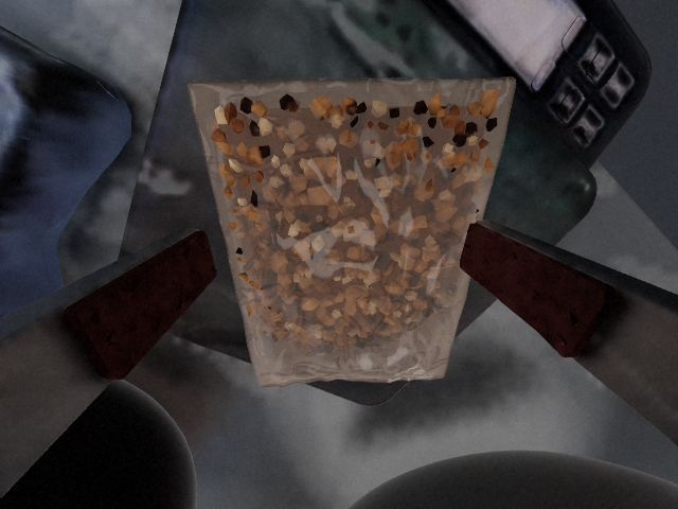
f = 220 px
1. camera to the spot at pixel 614,60 distance pls
Don't use digits.
ninety-nine millimetres
2. camera to the spot at pixel 197,25 distance pls
Don't use digits.
seventy-one millimetres
3. camera to the spot at pixel 417,384 distance pls
Don't use digits.
two hundred twenty-three millimetres
4. camera to the spot at pixel 192,477 distance pls
Don't use digits.
one hundred eighty-three millimetres
5. camera to the spot at pixel 30,372 distance pls
Don't use digits.
thirty millimetres
